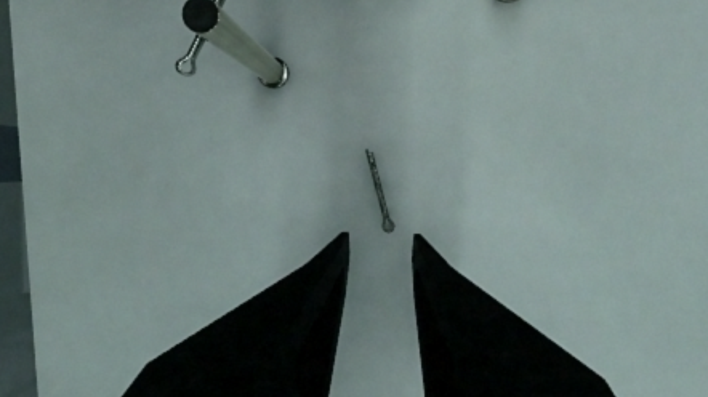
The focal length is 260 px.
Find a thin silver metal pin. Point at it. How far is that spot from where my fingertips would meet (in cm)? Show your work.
Where the fingertips would meet: at (381, 246), depth: about 11.5 cm
Thin silver metal pin: at (225, 29), depth: about 9.8 cm
Forward = object depth - fingertip depth = 9.8 - 11.5 = -1.7 cm
Right of the fingertips: about -5.9 cm
Down from the fingertips: about -8.5 cm
Distance = sqrt(forward^2 + right^2 + down^2) = sqrt((-1.7)^2 + (-5.9)^2 + (-8.5)^2) = 10.5 cm
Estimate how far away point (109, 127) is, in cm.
15.9
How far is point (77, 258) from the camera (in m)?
0.163
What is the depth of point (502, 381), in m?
0.039
